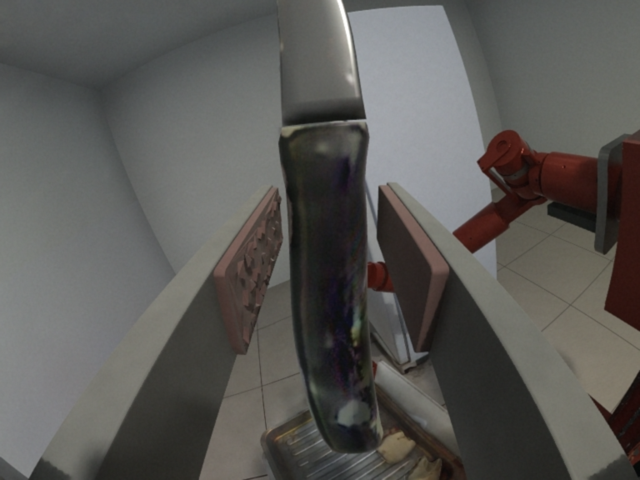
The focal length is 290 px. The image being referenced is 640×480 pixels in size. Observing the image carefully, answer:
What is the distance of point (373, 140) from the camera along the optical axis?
39.81 inches

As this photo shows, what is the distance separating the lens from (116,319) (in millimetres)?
1420

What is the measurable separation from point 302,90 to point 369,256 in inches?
44.36

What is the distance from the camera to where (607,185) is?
21.3 centimetres

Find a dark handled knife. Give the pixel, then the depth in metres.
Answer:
(330, 366), 0.097 metres

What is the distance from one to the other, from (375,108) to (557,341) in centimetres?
151.9

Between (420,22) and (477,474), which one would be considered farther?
(420,22)

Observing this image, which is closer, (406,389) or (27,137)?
(406,389)

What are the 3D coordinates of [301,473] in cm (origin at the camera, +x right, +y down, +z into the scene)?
(-4.2, 51.9, 49.3)

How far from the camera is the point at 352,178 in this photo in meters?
0.085

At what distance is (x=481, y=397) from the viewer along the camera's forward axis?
0.093 ft

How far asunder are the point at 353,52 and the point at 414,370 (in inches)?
64.63

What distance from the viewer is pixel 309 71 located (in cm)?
8.6

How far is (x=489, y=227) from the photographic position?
502 mm

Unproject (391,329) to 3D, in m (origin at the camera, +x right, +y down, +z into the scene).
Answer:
(0.342, 0.430, 1.312)

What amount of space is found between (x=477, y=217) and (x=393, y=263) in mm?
547

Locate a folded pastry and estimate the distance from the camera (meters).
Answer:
(392, 454), 0.458 meters

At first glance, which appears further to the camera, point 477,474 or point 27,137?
point 27,137

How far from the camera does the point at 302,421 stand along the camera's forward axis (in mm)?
626
